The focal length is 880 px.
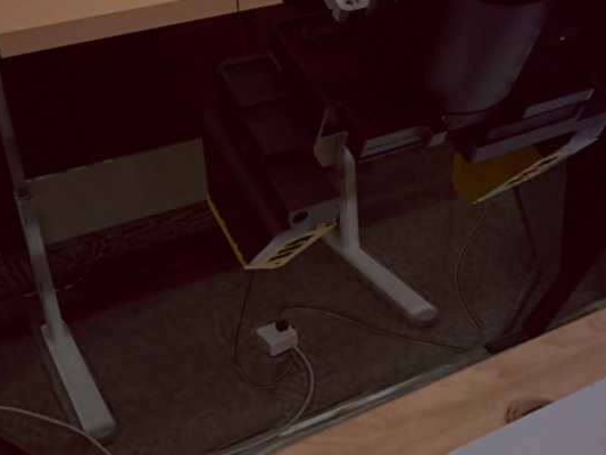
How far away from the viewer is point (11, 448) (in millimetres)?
1594

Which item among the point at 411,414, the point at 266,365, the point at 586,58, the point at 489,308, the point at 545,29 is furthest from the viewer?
the point at 489,308

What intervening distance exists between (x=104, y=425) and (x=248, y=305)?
50.3 cm

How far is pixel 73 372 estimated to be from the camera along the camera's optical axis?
5.883 ft

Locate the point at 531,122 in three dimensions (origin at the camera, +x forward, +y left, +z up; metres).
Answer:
(0.313, -0.081, 0.037)

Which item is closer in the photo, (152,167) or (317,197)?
(317,197)

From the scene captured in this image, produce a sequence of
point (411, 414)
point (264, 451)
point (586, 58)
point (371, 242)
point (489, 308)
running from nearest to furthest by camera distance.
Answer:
point (411, 414) → point (264, 451) → point (586, 58) → point (489, 308) → point (371, 242)

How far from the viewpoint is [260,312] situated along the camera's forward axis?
200.0 centimetres

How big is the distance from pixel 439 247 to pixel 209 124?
1.93 meters

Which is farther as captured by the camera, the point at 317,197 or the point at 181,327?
the point at 181,327

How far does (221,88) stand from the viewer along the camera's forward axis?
31.6cm

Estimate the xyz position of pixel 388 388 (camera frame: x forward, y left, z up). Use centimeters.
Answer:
(165.8, -16.0, -30.2)

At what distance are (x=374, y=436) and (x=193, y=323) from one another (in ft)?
4.21

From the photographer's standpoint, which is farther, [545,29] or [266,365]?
[266,365]

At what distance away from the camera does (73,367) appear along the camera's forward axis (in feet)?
5.93

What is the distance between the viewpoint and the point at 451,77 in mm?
282

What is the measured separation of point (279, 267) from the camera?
217.7 centimetres

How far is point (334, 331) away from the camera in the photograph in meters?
1.91

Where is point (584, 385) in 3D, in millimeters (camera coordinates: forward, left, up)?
(774, -246, -137)

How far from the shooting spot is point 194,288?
2118mm

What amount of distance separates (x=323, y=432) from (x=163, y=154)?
125.6 cm

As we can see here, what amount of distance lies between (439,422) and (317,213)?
0.49 meters

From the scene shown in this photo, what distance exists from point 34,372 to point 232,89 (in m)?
1.68
